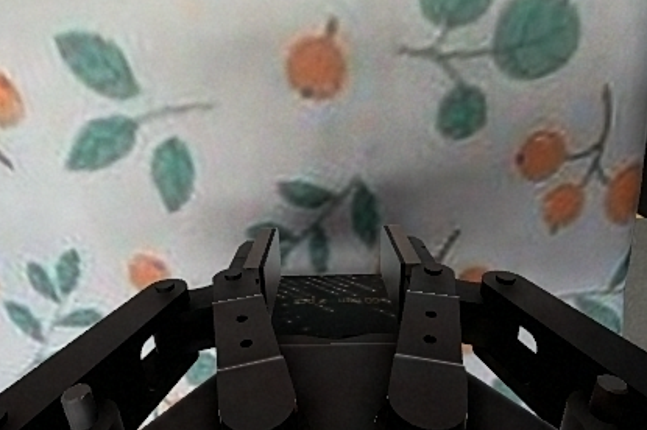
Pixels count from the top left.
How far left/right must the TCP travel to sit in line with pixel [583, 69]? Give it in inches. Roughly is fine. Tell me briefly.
4 inches to the right or so.

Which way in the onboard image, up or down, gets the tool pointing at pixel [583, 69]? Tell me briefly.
Move up in the image.

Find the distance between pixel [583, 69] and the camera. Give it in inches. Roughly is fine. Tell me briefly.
Looks like 6 inches.

